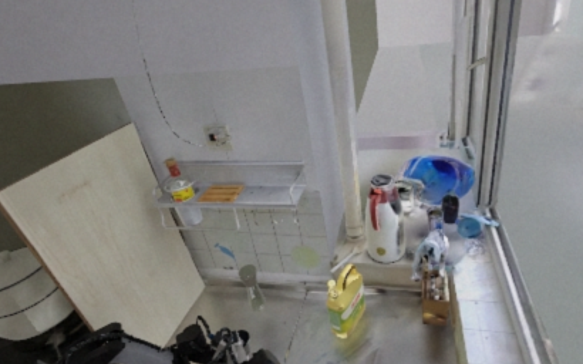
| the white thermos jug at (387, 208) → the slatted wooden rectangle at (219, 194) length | 561 mm |
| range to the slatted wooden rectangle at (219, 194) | 1174 mm |
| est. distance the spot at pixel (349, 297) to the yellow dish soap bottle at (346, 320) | 83 mm |
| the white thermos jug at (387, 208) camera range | 1107 mm |
